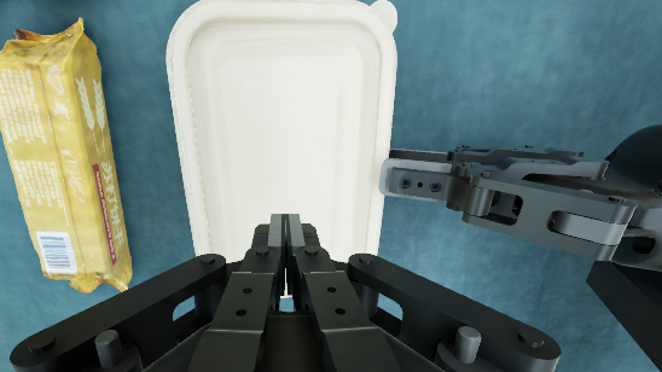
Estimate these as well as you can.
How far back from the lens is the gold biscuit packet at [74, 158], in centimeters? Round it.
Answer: It's roughly 21 centimeters from the lens.
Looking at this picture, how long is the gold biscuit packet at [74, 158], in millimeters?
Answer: My estimate is 193 millimeters.
